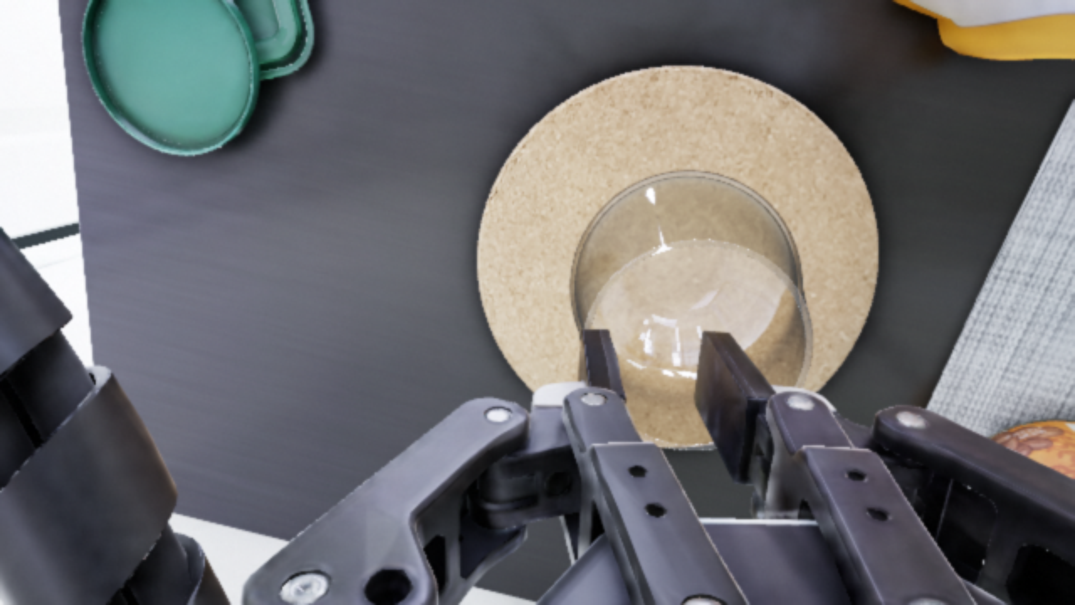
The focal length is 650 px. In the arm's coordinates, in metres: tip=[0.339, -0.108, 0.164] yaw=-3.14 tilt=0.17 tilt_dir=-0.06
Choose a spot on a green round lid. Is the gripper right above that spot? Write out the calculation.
Green round lid: at (131, 46)
Going straight down, the gripper lands at: (649, 246)
Offset right in the picture ≈ -0.251 m
Offset up in the picture ≈ 0.079 m
Picture right, in the arm's axes = (cos(yaw), sin(yaw)) = (cos(-3.14), sin(-3.14)) = (-1.000, -0.002)
Picture up, in the arm's axes = (-sin(yaw), cos(yaw)) = (0.002, -1.000)
Move = offset right × picture right + offset up × picture up = -0.251 × (-1.000, -0.002) + 0.079 × (0.002, -1.000) = (0.251, -0.078) m
New position = tip + move = (0.339, -0.108) + (0.251, -0.078) = (0.590, -0.186) m
Distance to move = √(0.251² + (-0.078)²) = 0.263 m
Lined up (within 0.02 m)? 0.263 ≥ 0.02, so no
